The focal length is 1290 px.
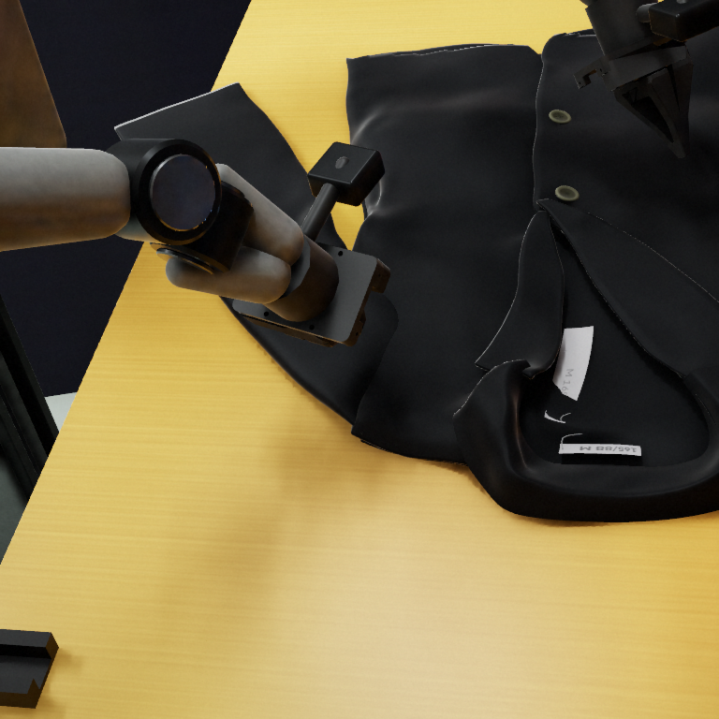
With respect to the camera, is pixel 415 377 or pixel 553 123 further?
pixel 553 123

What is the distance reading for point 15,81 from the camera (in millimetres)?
1100

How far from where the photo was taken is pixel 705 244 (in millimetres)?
1080

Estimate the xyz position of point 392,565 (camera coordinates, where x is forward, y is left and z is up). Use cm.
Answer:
(90.5, -2.3, -14.5)

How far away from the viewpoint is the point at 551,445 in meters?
0.959

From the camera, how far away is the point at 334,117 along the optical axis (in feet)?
4.368

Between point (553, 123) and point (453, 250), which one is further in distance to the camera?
point (553, 123)

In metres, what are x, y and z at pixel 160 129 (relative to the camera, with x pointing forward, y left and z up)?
(1.336, 0.206, 0.238)

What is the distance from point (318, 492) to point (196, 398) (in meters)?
0.154

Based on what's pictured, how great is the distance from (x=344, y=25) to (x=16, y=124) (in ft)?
1.607

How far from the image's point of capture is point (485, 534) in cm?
91.4

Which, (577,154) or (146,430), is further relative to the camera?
(577,154)

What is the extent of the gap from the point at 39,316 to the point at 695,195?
1272 mm

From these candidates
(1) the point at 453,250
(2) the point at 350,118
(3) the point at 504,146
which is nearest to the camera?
(1) the point at 453,250

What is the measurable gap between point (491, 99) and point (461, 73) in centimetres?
6.9

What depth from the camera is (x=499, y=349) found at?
1010mm

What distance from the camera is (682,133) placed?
3.521 ft

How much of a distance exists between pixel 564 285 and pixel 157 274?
37.1 centimetres

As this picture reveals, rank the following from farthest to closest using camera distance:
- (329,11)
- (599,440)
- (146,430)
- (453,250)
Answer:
(329,11) > (453,250) > (146,430) > (599,440)

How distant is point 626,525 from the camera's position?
2.963 ft

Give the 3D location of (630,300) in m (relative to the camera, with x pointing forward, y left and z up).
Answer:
(1.042, -0.219, 0.047)

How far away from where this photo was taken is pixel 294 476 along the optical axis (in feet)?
3.207

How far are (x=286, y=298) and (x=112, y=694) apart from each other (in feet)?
0.946
